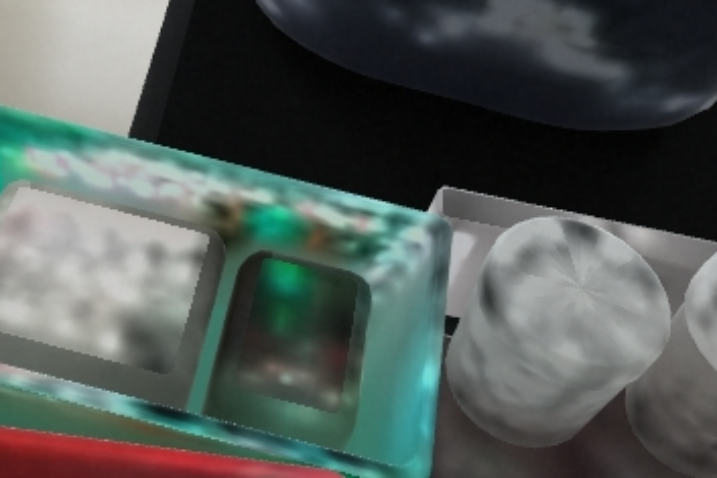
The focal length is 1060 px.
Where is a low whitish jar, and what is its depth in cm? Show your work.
Pixel: (476, 387)
Opposite edges: (450, 338), (582, 426)
Span in the image = √((582 - 450)² + (426 - 338)²) = 159 px
True span ≈ 4.4 cm
Depth = focal length · true span / span in the image = 1060 · 4.4 / 159 = 29.3 cm
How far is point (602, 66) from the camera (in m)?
0.731
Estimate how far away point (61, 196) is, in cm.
31.4
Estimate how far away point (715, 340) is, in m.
0.273
